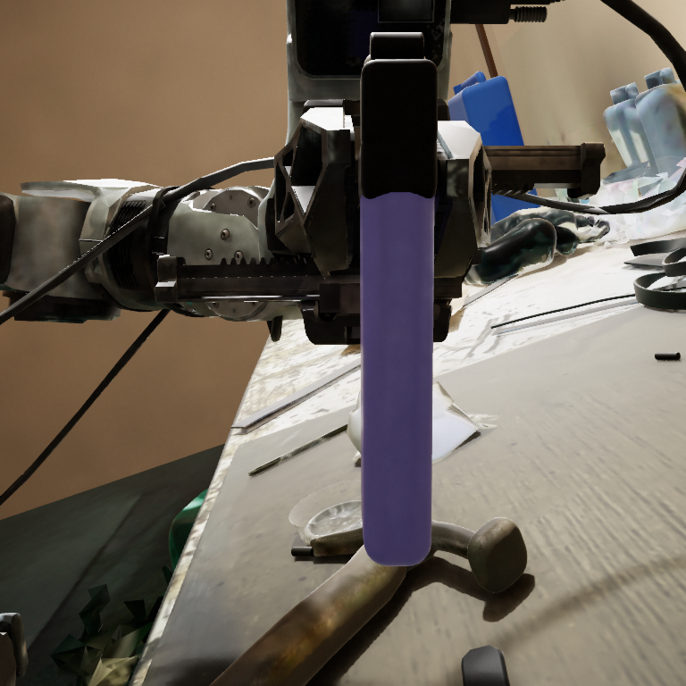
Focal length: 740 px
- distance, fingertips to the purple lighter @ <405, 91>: 70 mm
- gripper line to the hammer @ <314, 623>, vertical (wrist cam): down by 152 mm
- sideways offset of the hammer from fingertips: left by 20 mm
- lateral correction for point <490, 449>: right
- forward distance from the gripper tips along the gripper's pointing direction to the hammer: 186 mm
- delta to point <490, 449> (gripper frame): right by 86 mm, down by 159 mm and forward by 361 mm
